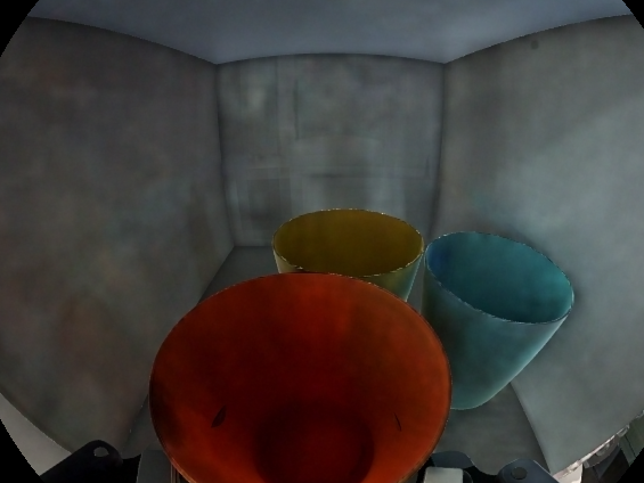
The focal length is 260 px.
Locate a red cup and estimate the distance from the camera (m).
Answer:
[323,332], 0.102 m

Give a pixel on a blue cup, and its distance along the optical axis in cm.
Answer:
(464,280), 14.2 cm

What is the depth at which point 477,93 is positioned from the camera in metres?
0.16

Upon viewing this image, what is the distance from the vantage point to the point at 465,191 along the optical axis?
20.1 cm

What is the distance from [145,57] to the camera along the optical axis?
0.360 feet

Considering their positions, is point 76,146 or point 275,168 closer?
point 76,146

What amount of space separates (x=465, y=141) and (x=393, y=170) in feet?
0.28

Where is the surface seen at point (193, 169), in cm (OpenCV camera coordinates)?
(-11.2, -6.2, 20.0)

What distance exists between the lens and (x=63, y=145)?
6.9 centimetres

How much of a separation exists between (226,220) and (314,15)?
0.23 m

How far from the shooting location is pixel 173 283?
0.17 meters

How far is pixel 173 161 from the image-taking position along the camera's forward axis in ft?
0.55

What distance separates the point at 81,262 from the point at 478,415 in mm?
225

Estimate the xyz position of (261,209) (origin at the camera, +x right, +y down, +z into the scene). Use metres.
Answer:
(-0.068, -0.036, 0.284)

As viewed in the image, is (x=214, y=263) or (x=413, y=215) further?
(x=413, y=215)

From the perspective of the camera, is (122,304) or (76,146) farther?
(122,304)

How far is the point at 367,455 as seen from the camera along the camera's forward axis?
9.1 centimetres

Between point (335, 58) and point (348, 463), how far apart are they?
306 mm

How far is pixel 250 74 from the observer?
0.22 m
